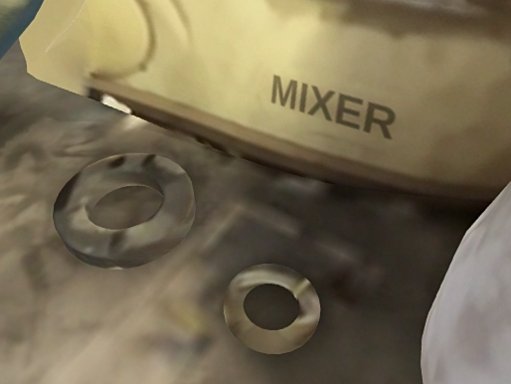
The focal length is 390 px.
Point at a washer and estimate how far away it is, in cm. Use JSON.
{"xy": [274, 274], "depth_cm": 14.7}
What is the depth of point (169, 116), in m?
0.20
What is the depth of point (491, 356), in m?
0.08
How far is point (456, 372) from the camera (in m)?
0.10
